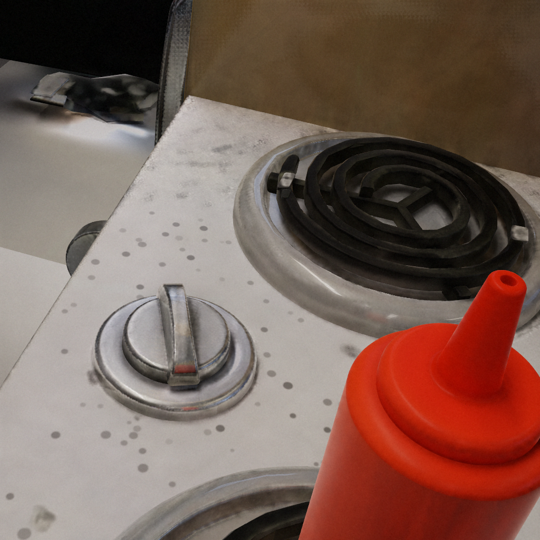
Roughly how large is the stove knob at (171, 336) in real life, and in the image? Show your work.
Real size ≈ 3.5 cm
Endpoints: (135, 308), (216, 372)
Apparent size = √((216 - 135)² + (372 - 308)²) = 103 px
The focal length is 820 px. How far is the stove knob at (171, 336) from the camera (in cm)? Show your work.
Distance from the camera = focal length · real size / apparent size = 820 · 3.5 / 103 = 27.9 cm
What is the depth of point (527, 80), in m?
0.375
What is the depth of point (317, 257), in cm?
31.4
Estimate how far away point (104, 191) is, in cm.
130.8
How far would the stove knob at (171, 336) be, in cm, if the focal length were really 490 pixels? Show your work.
Distance from the camera = focal length · real size / apparent size = 490 · 3.5 / 103 = 16.7 cm
